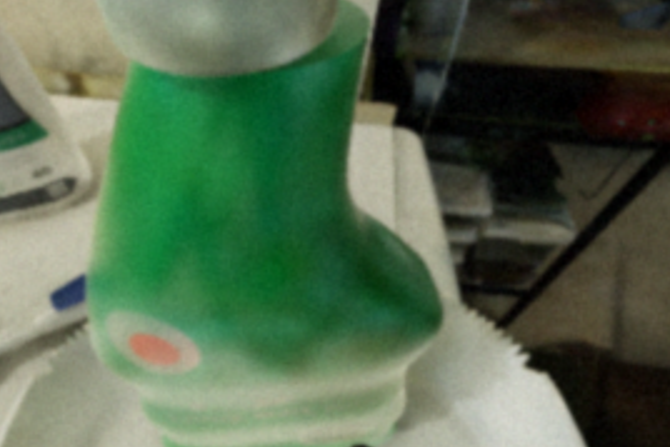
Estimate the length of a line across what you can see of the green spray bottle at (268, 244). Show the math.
Actual size ≈ 7.3 cm
Endpoints: (85, 292), (374, 217)
Apparent size = √((374 − 85)² + (292 − 217)²) = 299 px
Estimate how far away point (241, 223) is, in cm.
6.6
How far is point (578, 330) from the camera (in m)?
1.35
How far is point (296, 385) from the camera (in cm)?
11.9
